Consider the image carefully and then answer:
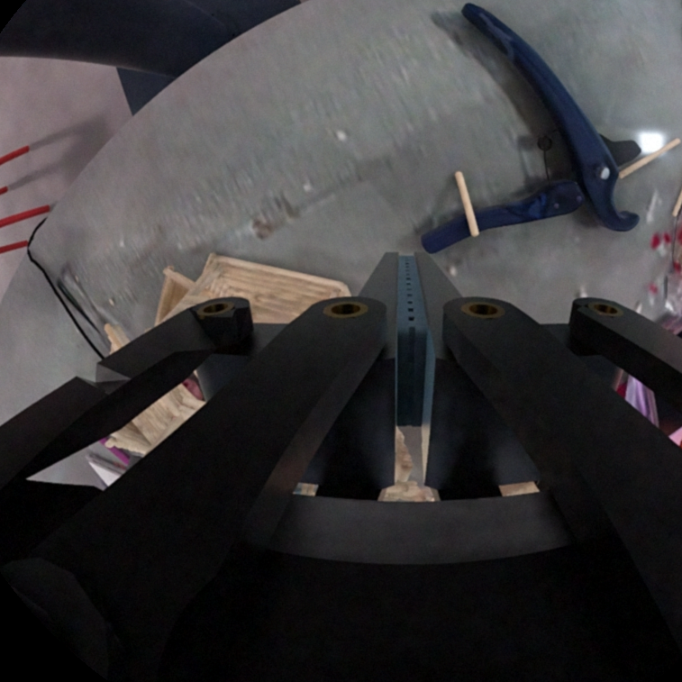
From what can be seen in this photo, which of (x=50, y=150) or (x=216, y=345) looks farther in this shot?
(x=50, y=150)

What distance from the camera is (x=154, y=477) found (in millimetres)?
18

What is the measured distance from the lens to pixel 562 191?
157 mm

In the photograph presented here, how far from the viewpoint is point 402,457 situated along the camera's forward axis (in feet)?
0.565

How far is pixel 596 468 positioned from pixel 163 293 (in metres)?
0.245

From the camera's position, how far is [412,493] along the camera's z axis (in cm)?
18.7

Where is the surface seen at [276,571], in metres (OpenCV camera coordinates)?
(-0.004, 0.014, 0.016)

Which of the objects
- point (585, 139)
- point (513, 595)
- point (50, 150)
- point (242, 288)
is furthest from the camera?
point (50, 150)

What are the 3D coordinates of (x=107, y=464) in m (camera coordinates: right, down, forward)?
(-0.443, 0.243, 0.471)

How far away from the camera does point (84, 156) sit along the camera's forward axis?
2.761 ft

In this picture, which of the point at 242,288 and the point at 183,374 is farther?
the point at 242,288

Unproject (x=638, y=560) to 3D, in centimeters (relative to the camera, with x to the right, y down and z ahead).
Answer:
(1.4, 1.2, 0.8)

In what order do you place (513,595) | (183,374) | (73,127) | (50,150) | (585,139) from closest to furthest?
(513,595)
(183,374)
(585,139)
(73,127)
(50,150)

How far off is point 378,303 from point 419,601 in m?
0.036

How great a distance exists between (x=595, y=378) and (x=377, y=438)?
3.0 centimetres

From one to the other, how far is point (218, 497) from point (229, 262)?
228 mm

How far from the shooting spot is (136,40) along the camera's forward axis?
24.5 cm

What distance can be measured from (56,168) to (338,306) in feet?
5.443

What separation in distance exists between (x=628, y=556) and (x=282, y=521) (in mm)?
22

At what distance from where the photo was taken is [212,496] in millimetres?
17

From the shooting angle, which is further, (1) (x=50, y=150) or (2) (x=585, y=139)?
(1) (x=50, y=150)

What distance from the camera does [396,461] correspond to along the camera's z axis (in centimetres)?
17.5

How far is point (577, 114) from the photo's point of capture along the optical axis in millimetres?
124
